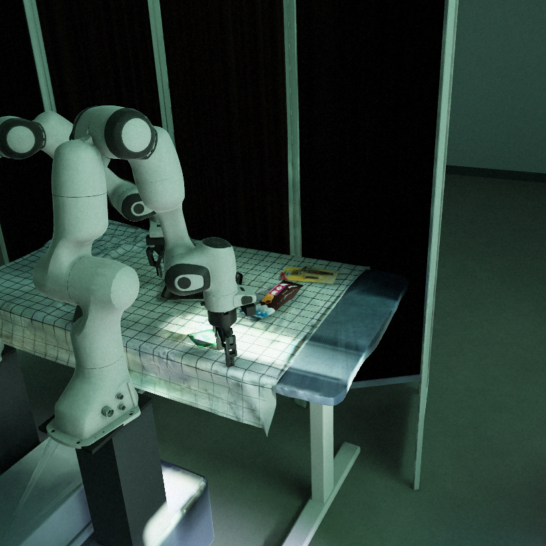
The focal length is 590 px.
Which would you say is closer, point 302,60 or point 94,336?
point 94,336

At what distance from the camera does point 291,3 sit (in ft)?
6.138

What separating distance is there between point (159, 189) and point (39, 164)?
4.861 ft

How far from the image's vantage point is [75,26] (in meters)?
2.221

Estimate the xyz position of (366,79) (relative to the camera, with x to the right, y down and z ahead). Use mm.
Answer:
(315, -655, 1998)

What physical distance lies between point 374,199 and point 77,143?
1269 millimetres

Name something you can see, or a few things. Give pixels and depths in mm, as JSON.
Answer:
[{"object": "yellow carded tool package", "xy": [327, 275], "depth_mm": 2002}]

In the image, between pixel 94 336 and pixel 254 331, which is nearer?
pixel 94 336

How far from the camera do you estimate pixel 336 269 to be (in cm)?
204.4

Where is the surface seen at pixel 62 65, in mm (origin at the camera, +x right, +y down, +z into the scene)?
(-838, -825, 2317)

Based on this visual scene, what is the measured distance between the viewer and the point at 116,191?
1800 millimetres

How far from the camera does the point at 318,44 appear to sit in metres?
1.933

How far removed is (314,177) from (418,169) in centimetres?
38.1

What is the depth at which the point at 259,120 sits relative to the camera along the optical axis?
210.5cm

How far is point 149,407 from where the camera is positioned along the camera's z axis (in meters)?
1.462

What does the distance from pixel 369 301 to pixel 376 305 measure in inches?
1.27

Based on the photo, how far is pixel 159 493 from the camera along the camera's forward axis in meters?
1.571

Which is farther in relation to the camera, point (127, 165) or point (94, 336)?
point (127, 165)
